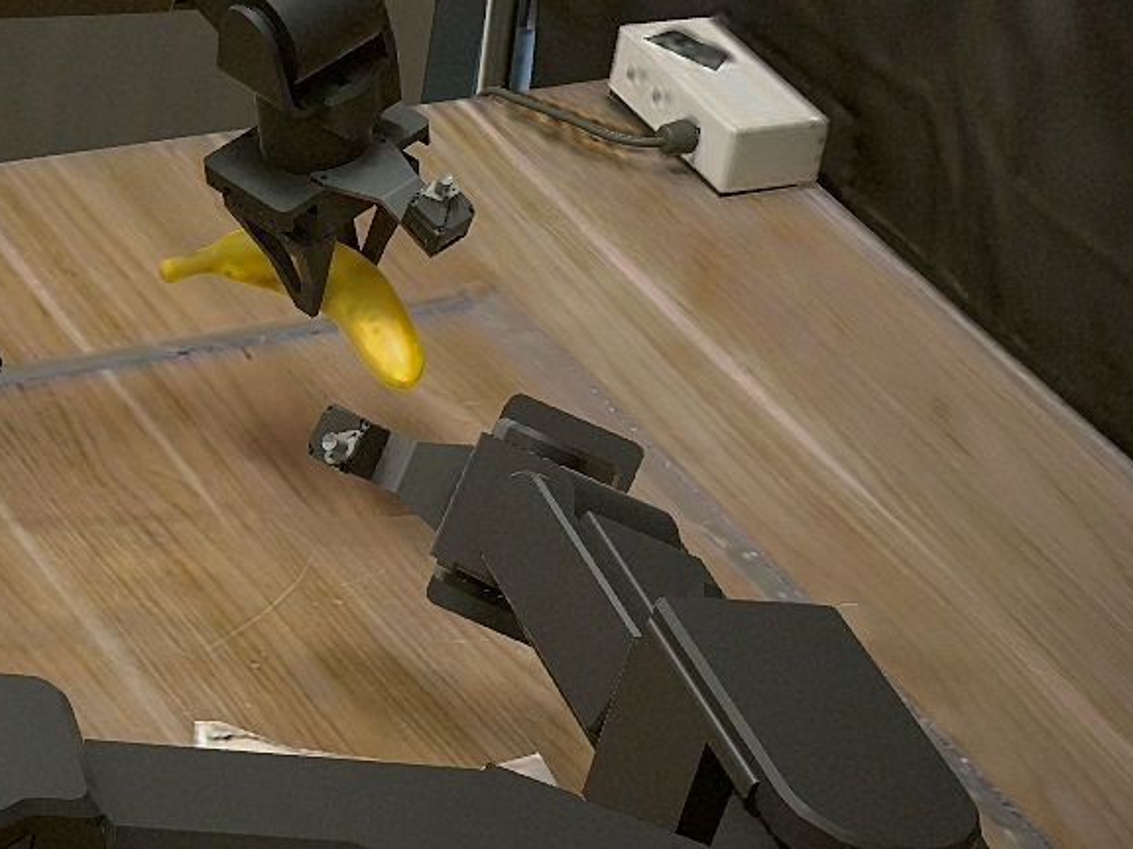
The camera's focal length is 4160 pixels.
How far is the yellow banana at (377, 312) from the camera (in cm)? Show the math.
Physical span: about 3.5 cm
Opposite edges: (346, 337), (399, 295)
Apparent span = sqrt((399 - 346)^2 + (337 - 295)^2) = 68 px
Depth = focal length * physical span / apparent span = 4160 * 3.5 / 68 = 214.1 cm
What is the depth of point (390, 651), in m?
2.072
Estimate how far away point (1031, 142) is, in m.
2.407
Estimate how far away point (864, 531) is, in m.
2.224
